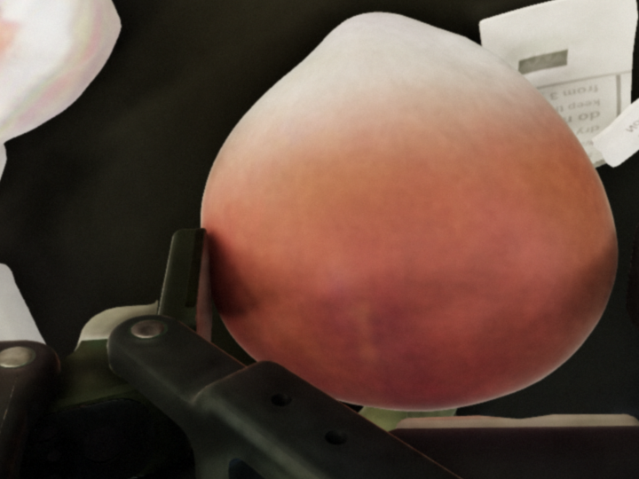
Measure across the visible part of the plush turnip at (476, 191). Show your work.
True size ≈ 7.4 cm
Opposite edges: (276, 83), (617, 267)
Size in the image = √((617 - 276)² + (267 - 83)²) = 387 px
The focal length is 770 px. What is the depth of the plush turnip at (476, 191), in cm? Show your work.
Depth = focal length · true size / size in the image = 770 · 7.4 / 387 = 14.7 cm
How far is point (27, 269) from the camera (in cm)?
21.6
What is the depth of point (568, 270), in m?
0.136
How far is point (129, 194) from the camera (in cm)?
20.3
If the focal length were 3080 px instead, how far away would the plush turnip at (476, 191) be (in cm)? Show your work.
Depth = focal length · true size / size in the image = 3080 · 7.4 / 387 = 58.9 cm
